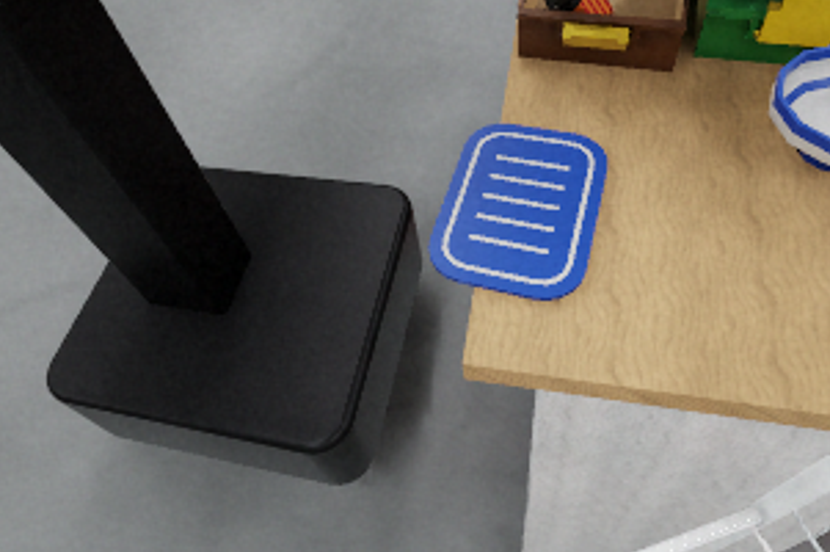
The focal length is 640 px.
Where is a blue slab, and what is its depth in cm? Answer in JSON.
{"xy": [536, 249], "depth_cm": 50.3}
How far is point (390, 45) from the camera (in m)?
2.12
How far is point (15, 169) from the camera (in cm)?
200.1
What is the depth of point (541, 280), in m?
0.49
